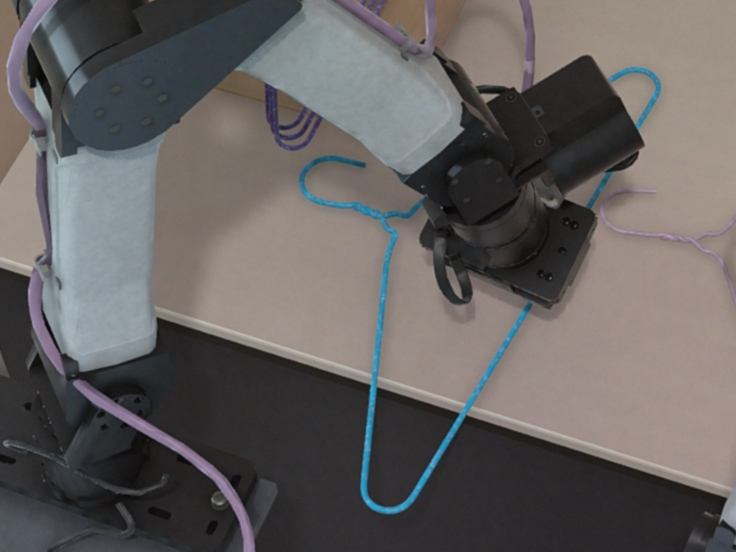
Q1. What is the distance between the camera and the pale purple hanger near (678, 237)? Answer in feet. Spell it out.
A1. five feet

Q2. How much distance separates the camera from the bright blue hanger near (378, 337)? Answer in feet. Spell it out.
A2. five feet

Q3. Tell me the distance from the viewpoint to the spot at pixel (387, 108). Answer in feet. Spell it out.
A3. four feet

